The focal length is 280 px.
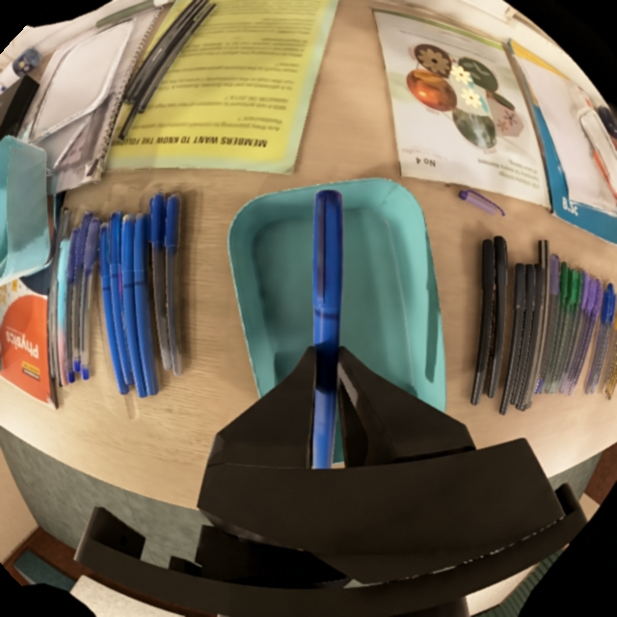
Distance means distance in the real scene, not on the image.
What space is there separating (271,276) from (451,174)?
0.572ft

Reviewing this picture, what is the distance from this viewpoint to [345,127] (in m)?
0.19

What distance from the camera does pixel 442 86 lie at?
0.606ft

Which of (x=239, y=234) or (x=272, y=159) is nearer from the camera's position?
(x=239, y=234)

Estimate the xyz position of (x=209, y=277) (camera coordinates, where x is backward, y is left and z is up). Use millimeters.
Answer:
(-200, 75, 24)

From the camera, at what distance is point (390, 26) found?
0.578 ft

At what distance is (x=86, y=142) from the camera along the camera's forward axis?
174 mm

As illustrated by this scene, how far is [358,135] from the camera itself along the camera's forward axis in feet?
0.63

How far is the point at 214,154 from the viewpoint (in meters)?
0.19

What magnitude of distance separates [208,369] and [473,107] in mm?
349

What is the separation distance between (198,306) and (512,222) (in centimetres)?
28.9

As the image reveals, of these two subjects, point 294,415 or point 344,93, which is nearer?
point 294,415

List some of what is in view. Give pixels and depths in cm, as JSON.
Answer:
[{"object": "white booklet", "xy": [455, 129], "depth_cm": 19.0}, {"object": "blue textbook", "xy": [582, 217], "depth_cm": 19.7}, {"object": "black pen", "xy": [488, 300], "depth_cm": 19.6}, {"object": "bright blue pen", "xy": [149, 383], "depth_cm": 19.5}]

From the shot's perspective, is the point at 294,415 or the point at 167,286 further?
the point at 167,286

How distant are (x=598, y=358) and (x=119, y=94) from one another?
63.3 centimetres

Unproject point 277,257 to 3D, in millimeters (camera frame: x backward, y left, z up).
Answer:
(-196, 23, 36)

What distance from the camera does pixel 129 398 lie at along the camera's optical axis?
0.679 feet

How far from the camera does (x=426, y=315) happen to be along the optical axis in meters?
0.17
